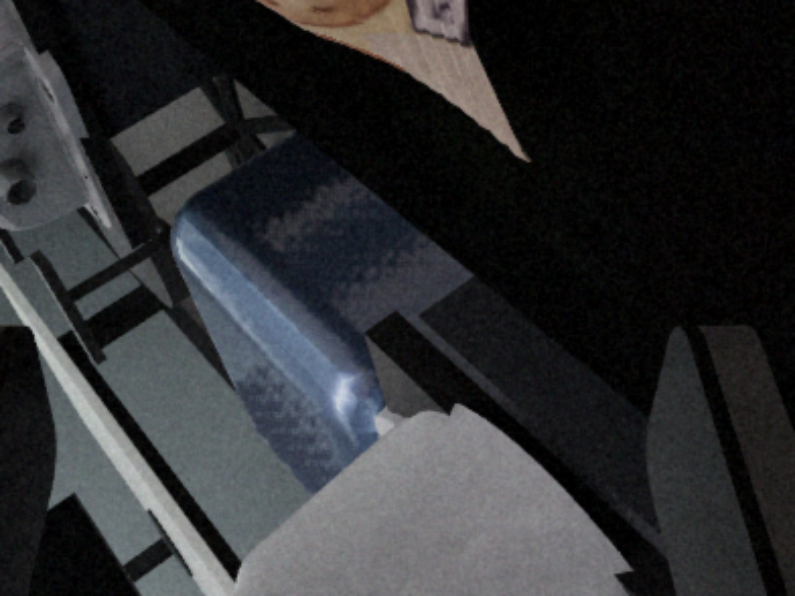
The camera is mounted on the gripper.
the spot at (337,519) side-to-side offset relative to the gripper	0.2 cm left
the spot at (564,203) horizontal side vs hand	right
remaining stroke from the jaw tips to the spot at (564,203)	12.7 cm
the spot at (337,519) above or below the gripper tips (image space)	below
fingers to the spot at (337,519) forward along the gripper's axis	15.4 cm
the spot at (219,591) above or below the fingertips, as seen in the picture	below
